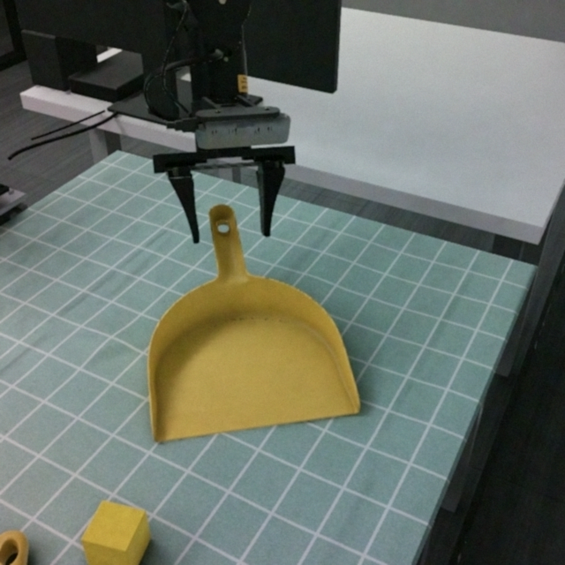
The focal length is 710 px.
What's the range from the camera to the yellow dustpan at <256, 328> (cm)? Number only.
71.4
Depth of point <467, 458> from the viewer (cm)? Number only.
131.4
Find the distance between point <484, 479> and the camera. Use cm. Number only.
138.4
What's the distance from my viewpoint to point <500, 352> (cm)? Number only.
69.3
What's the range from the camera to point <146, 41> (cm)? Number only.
103.2
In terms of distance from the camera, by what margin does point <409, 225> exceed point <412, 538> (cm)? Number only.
171.0
